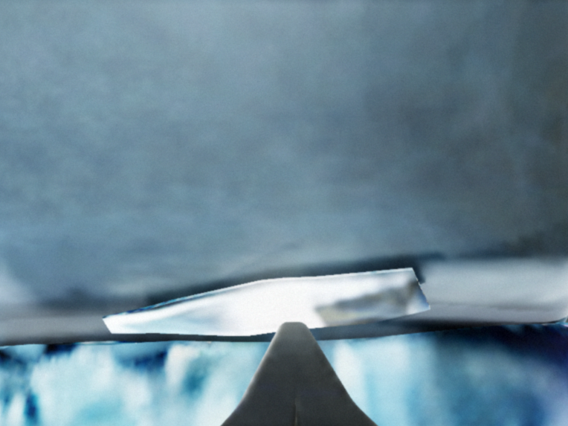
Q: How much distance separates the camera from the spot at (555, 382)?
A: Approximately 12.8 cm.
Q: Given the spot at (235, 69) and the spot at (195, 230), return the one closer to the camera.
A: The spot at (235, 69).
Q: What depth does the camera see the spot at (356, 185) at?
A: Approximately 9.8 cm.
